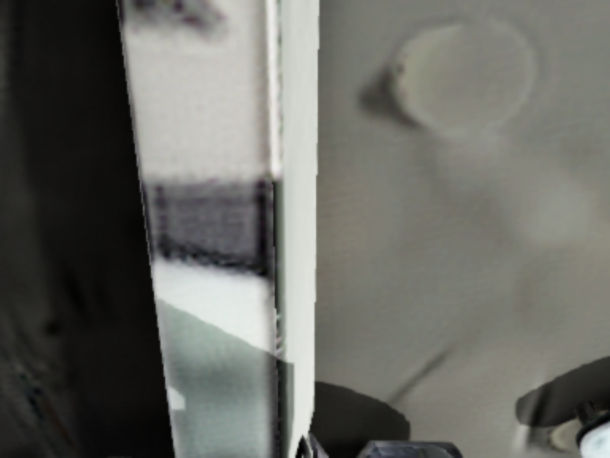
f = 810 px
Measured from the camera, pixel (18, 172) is five inches away.
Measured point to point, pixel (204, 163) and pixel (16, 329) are two inches apart.
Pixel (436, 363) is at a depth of six inches.
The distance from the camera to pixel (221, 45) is three inches.
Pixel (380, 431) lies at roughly six inches from the camera.
